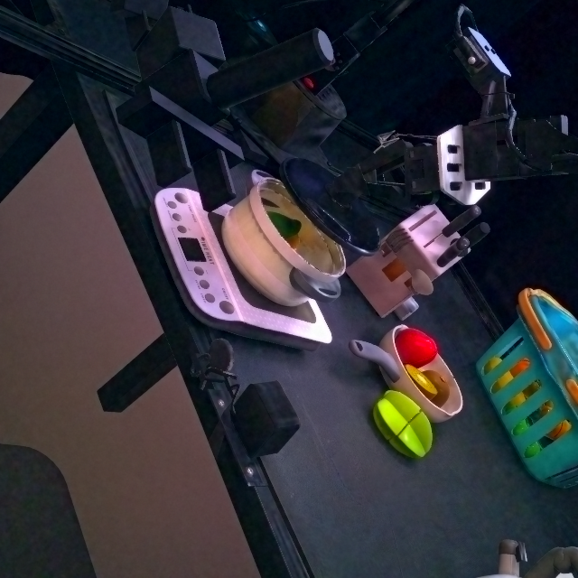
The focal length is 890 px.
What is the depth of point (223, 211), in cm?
85.7
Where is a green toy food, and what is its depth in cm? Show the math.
Location: (384, 412)
Endpoints: (378, 427), (407, 396)
Size in pixels = √((407 − 378)² + (427 − 396)²) = 42 px
Actual size ≈ 4.3 cm
Distance = focal length × actual size ÷ size in pixels = 890 × 4.3 ÷ 42 = 91.1 cm
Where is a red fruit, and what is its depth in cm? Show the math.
Location: (415, 344)
Endpoints: (409, 327), (420, 360)
Size in pixels = √((420 − 409)² + (360 − 327)²) = 35 px
Actual size ≈ 4.0 cm
Distance = focal length × actual size ÷ size in pixels = 890 × 4.0 ÷ 35 = 101.7 cm
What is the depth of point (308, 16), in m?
1.264
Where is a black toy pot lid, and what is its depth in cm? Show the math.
Location: (321, 205)
Endpoints: (279, 164), (381, 245)
Size in pixels = √((381 − 279)² + (245 − 164)²) = 130 px
Actual size ≈ 11.8 cm
Distance = focal length × actual size ÷ size in pixels = 890 × 11.8 ÷ 130 = 80.8 cm
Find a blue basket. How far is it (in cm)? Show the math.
Location: (559, 378)
Endpoints: (526, 288), (526, 470)
Size in pixels = 470 − 288 = 182 px
Actual size ≈ 23.4 cm
Distance = focal length × actual size ÷ size in pixels = 890 × 23.4 ÷ 182 = 114.4 cm
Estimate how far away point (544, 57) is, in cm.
142.2
